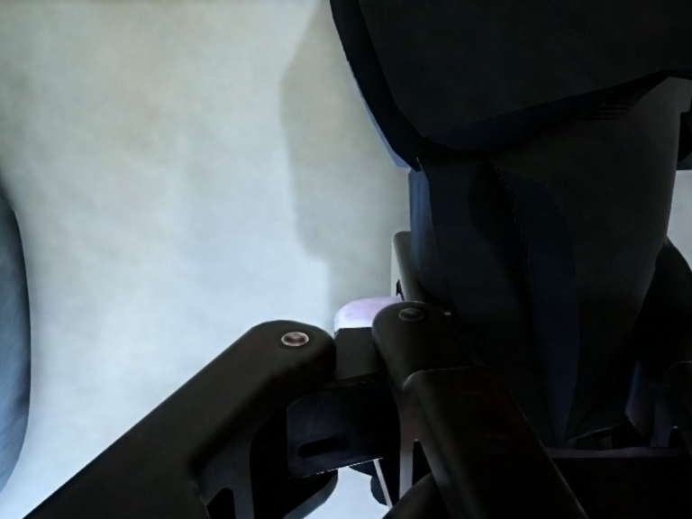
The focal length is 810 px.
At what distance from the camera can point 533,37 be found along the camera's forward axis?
0.109 m

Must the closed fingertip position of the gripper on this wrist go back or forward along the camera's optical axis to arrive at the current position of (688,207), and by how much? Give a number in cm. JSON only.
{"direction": "forward", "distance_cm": 2.0}

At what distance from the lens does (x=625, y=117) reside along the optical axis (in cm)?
10.9

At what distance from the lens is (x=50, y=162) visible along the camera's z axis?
183 mm

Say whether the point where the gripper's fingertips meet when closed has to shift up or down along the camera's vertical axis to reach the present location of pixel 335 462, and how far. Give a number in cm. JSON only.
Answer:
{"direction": "down", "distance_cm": 2.8}

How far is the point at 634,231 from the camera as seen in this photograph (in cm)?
10.8

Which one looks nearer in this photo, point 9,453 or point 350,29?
point 350,29

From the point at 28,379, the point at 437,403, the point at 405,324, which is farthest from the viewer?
the point at 28,379

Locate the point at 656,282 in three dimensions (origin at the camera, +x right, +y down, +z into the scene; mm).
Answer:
(48, 4, 124)

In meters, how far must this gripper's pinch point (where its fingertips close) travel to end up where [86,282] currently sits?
0.098

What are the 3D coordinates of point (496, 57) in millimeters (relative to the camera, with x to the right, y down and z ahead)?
(20, -27, 109)

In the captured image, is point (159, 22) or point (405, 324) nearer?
point (405, 324)

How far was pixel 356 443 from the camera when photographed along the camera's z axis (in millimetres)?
122

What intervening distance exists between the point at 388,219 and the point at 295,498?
0.086 metres

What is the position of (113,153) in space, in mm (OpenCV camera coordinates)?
(-52, -24, 182)

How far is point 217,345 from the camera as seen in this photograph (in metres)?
0.210

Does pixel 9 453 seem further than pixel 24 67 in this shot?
Yes

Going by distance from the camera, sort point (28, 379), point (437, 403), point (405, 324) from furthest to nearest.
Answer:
point (28, 379) > point (405, 324) > point (437, 403)

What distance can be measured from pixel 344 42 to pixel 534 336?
56 millimetres

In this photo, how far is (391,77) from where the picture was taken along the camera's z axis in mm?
117

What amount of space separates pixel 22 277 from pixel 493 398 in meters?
0.140

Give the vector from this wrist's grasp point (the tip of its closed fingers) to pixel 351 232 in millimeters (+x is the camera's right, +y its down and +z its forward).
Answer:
(-28, -9, 22)

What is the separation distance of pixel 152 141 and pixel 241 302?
0.047 metres

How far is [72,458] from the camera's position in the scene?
231mm

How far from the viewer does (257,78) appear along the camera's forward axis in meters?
0.173

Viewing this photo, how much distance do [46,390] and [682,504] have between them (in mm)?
175

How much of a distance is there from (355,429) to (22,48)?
0.109m
